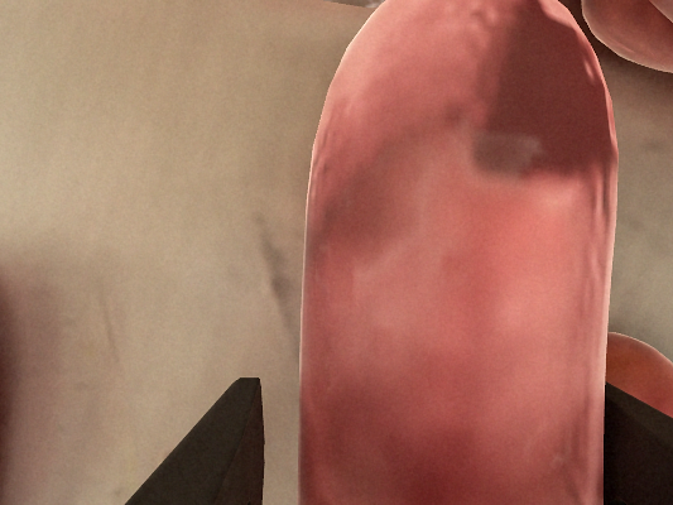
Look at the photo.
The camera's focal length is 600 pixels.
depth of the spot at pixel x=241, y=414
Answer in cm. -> Around 6 cm.
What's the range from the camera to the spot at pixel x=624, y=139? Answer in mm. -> Around 144 mm.
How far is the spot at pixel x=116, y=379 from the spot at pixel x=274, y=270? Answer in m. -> Around 0.05 m.
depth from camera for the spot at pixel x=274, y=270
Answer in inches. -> Around 6 in.
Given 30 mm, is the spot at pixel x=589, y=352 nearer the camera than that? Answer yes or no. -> No.
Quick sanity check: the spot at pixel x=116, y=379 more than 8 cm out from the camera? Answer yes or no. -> Yes.
